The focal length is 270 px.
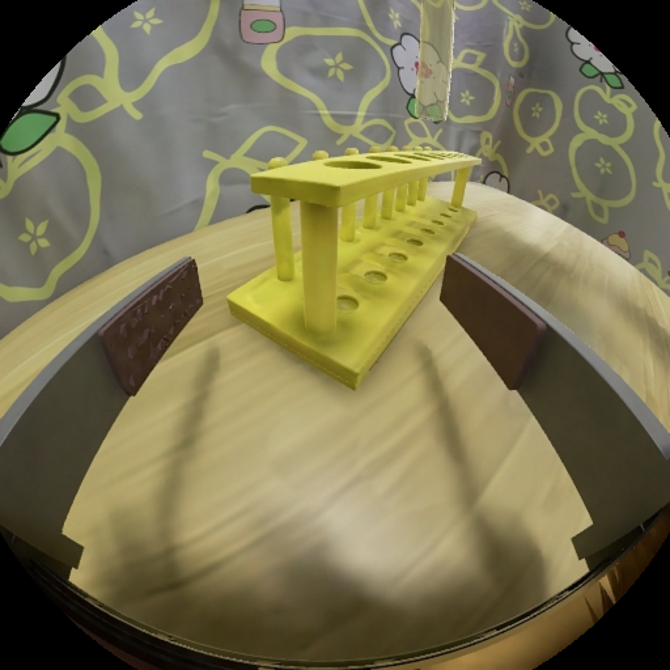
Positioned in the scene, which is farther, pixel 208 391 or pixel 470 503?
pixel 208 391

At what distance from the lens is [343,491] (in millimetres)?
80

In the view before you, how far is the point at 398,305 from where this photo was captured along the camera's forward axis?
13.0 cm

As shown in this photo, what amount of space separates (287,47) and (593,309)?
0.42m

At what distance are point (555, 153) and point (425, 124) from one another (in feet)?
0.94

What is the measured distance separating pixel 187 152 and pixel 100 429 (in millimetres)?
275

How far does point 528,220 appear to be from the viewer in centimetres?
32.2

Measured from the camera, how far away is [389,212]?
21.3cm

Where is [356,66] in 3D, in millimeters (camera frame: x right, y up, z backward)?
(29, 362, -230)

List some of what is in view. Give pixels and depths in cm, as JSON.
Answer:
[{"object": "yellow test tube rack", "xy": [363, 288], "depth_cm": 14.0}, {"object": "clear test tube", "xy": [436, 54], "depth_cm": 8.1}]

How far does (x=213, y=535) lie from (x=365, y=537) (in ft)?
0.17

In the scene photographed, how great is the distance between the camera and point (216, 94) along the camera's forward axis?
182 mm

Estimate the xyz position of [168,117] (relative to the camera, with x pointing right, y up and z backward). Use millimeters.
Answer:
(-162, 211, -162)

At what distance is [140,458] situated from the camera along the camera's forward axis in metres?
0.08

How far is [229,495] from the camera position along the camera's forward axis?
7.7 cm

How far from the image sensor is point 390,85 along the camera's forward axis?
0.899ft

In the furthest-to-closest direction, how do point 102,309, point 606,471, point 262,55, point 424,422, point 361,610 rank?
point 262,55 > point 102,309 > point 424,422 > point 361,610 > point 606,471

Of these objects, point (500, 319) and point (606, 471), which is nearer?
point (606, 471)
